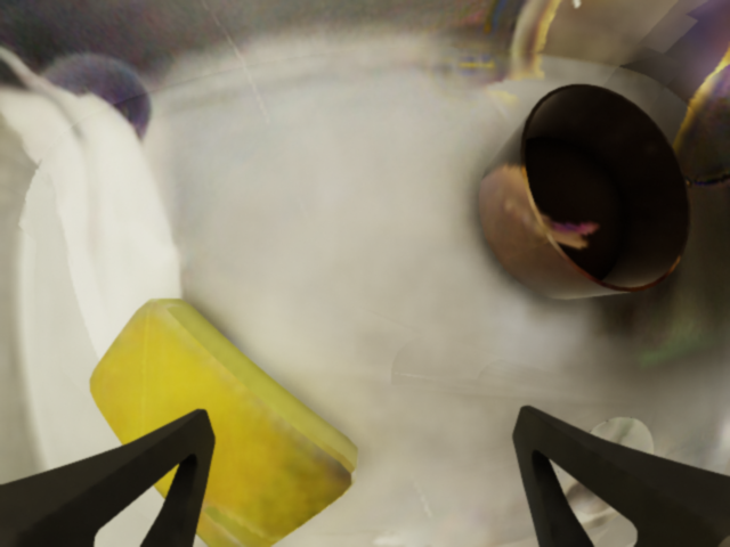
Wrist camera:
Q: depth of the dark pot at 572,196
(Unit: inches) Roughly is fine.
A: 5 inches from the camera.
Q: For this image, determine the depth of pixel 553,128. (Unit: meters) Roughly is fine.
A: About 0.13 meters from the camera.
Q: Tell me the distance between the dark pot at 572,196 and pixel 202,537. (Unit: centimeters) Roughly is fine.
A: It's about 22 centimeters.
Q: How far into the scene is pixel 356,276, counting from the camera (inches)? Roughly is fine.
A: 6 inches from the camera.
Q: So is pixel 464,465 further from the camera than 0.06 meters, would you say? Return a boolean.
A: true
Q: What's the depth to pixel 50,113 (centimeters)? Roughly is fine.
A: I'd say 13 centimeters.
